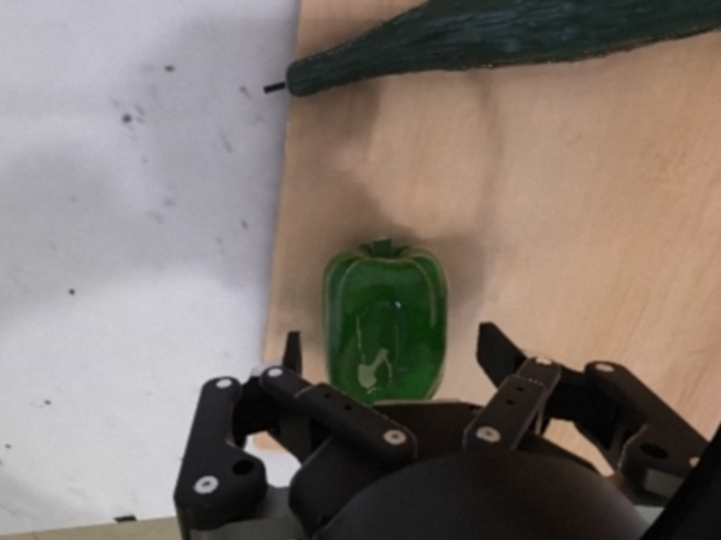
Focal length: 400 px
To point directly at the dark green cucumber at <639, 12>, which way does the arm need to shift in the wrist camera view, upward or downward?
Up.

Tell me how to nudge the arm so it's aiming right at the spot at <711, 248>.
Right: 0.194 m and up: 0.035 m.

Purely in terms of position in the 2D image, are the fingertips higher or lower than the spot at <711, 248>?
Lower.

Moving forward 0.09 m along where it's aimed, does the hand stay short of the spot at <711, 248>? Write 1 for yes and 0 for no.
0

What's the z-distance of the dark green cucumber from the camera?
0.165 m.

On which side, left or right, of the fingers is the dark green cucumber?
Right.

